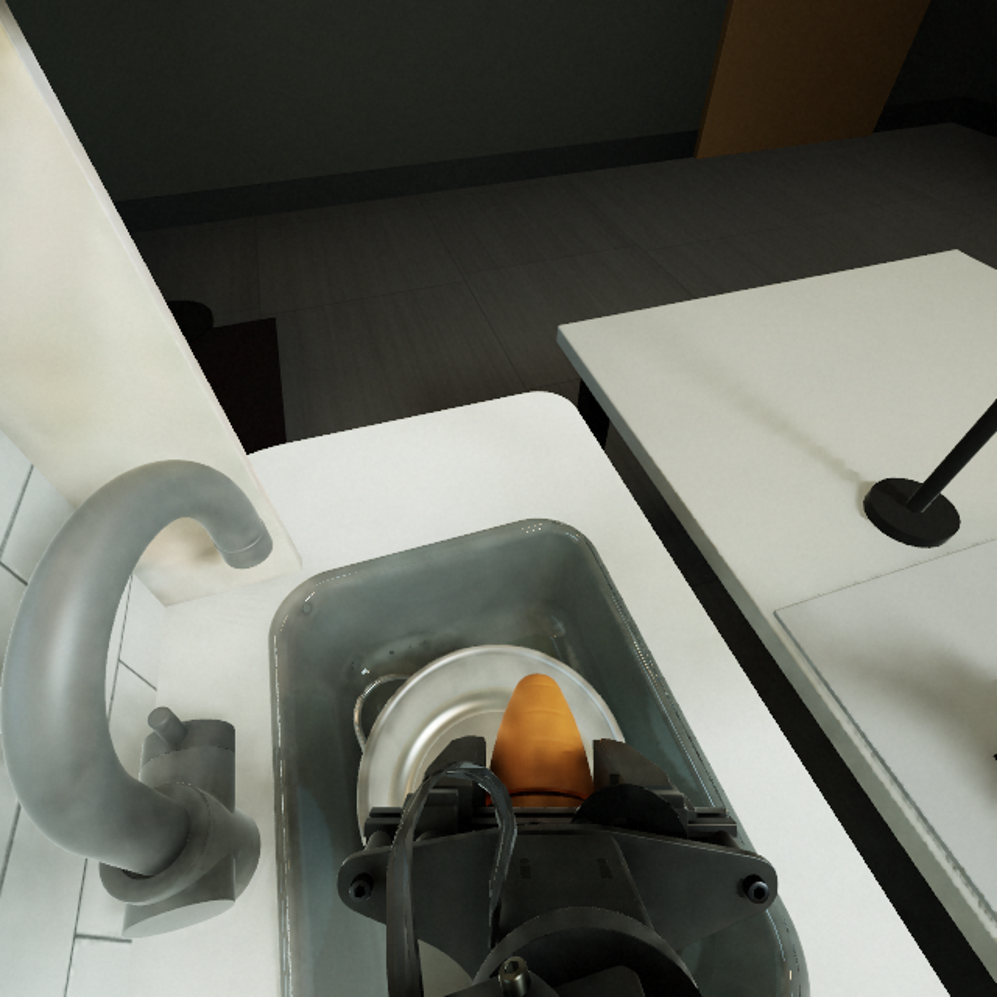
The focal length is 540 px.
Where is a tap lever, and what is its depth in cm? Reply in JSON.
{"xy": [165, 740], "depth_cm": 19.9}
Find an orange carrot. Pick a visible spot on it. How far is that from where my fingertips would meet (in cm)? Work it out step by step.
Where the fingertips would meet: at (538, 770), depth ≈ 18.7 cm
Orange carrot: at (524, 748), depth ≈ 17.5 cm
Forward = object depth − fingertip depth = 17.5 − 18.7 = -1.2 cm
Right of the fingertips ≈ -0.6 cm
Down from the fingertips ≈ -1.3 cm
Distance = √(forward² + right² + down²) = √((-1.2)² + (-0.6)² + (-1.3)²) = 1.9 cm
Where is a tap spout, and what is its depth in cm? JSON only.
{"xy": [67, 740], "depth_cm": 13.0}
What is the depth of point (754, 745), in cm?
23.8
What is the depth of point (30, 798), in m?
0.130
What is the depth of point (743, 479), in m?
0.507
